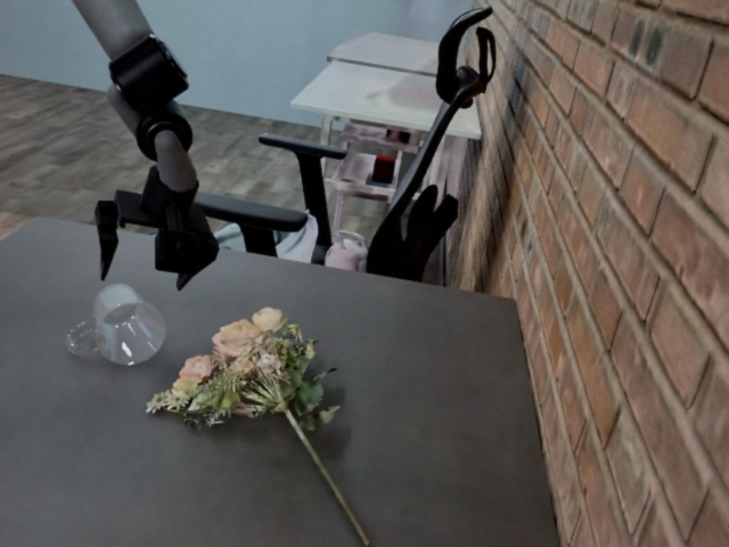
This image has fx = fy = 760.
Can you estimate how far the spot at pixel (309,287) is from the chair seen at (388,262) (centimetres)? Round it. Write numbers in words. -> Fifty-four centimetres
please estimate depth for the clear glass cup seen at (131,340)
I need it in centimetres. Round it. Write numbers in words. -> Ninety-five centimetres
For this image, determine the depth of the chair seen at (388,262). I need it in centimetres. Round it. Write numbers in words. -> One hundred seventy centimetres
